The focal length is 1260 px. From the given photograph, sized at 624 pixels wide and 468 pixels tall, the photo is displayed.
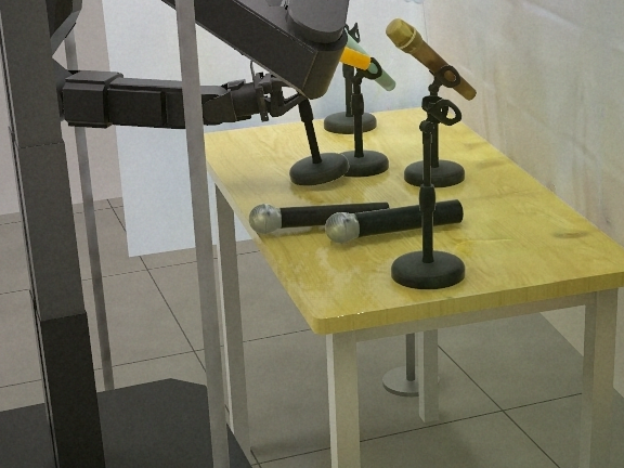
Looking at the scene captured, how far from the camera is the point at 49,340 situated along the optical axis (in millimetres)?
2144

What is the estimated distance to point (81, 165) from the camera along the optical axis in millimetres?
2641

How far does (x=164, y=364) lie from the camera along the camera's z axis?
326.0cm

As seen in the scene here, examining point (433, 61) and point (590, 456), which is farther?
point (433, 61)

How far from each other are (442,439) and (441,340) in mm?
501

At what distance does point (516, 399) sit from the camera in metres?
3.010

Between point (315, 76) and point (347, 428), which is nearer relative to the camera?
point (315, 76)

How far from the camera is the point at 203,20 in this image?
1744mm

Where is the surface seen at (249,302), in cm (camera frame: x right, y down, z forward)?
(-17.8, 19.6, 359.6)

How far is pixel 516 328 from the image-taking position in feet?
11.039

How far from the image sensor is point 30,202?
2055 mm

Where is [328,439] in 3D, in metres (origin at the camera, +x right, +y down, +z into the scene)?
(0.038, 0.469, 2.876)

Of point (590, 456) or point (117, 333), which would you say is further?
point (117, 333)

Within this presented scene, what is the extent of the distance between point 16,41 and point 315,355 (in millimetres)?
1517

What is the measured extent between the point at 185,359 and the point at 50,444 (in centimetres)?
87.2

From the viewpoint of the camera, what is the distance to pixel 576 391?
3.032 m

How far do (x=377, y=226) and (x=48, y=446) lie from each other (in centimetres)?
85.6
